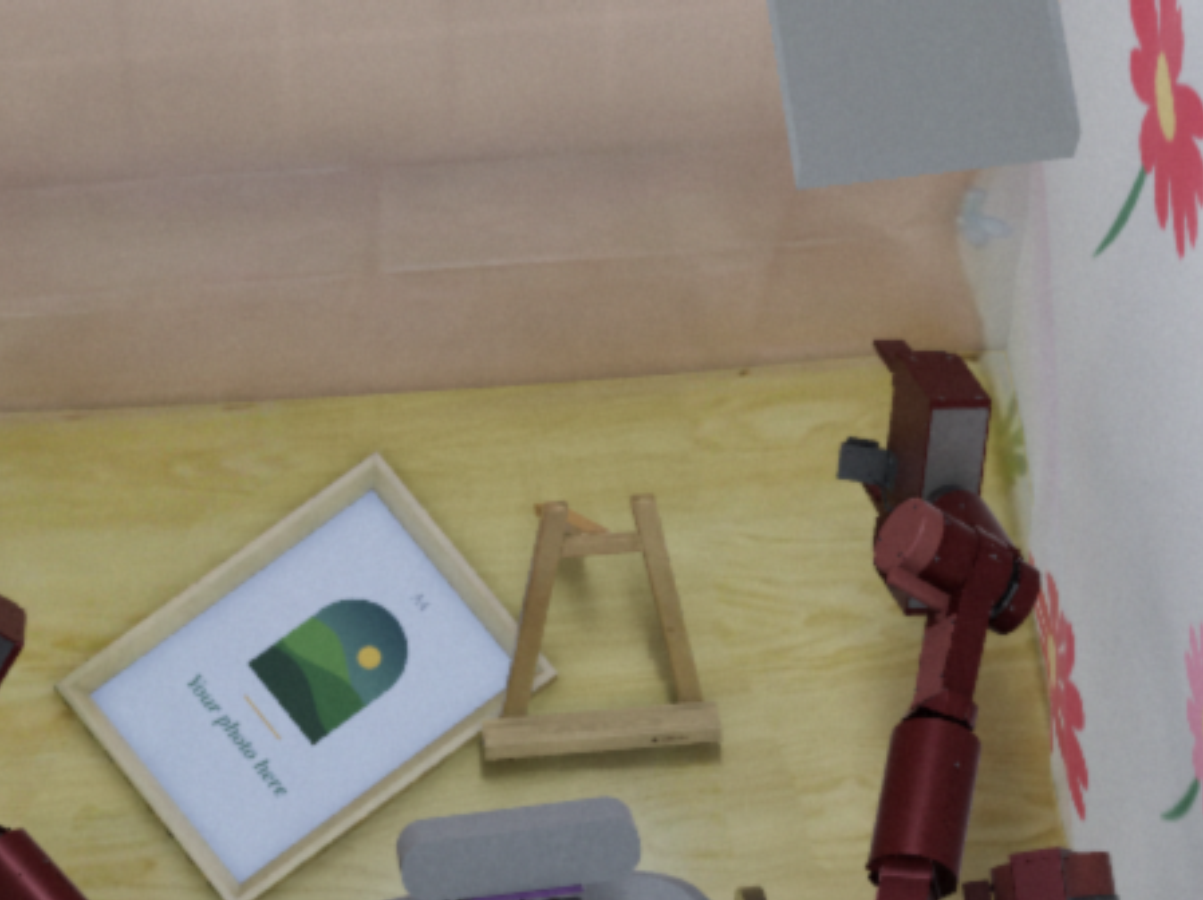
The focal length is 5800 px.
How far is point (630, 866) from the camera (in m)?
3.745
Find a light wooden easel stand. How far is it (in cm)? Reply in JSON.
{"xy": [604, 732], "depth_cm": 442.1}
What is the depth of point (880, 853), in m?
3.695
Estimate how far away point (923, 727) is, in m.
3.732
